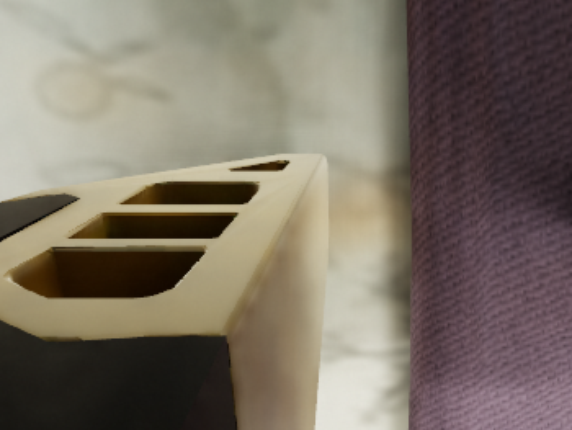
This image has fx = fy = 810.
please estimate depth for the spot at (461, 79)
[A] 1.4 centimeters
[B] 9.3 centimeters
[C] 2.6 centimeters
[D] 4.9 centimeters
B
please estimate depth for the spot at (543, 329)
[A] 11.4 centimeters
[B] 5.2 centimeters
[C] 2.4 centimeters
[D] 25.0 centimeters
A
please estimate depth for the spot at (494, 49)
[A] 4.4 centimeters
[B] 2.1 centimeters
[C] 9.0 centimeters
C
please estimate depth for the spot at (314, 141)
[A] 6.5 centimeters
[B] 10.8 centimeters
B
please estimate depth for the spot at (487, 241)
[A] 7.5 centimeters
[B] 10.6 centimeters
B
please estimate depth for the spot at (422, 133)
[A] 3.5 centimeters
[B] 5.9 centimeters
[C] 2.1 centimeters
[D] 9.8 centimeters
D
